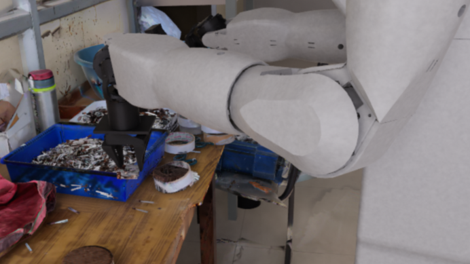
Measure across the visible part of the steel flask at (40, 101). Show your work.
Real size ≈ 6.5 cm
Edges: (31, 103), (56, 98)
Size in the image = √((56 - 31)² + (103 - 98)²) = 25 px
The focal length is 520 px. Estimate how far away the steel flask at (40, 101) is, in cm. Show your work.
Depth = focal length × real size / size in the image = 520 × 6.5 / 25 = 135.2 cm
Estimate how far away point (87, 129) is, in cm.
131.5
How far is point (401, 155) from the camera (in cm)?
66.6
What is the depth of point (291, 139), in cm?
53.3
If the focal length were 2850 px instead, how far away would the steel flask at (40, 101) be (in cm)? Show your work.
Depth = focal length × real size / size in the image = 2850 × 6.5 / 25 = 741.0 cm
